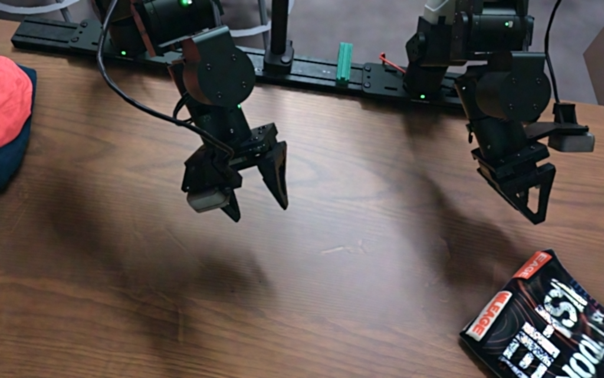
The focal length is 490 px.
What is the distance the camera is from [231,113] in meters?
0.54

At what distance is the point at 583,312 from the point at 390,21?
1.64 meters

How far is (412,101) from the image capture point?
81.9 cm

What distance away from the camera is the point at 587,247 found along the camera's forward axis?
721mm

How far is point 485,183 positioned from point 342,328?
0.33 meters

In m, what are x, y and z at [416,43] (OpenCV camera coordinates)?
(0.171, -0.216, 0.723)

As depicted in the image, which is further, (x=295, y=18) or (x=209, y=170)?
(x=295, y=18)

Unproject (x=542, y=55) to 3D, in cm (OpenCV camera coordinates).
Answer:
(24.6, -13.7, 49.8)

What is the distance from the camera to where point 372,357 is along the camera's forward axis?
2.028ft

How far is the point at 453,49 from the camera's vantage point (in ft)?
1.95

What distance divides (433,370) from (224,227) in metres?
0.34

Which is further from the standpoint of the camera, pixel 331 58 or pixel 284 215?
pixel 331 58

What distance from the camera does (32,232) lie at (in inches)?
26.45

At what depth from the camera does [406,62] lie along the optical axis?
1923 millimetres

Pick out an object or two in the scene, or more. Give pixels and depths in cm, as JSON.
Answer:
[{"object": "dark blue cloth", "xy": [9, 165], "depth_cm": 70.4}]

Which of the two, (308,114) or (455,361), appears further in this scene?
(308,114)

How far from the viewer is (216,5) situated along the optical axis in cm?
50.9

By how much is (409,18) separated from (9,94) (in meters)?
1.69
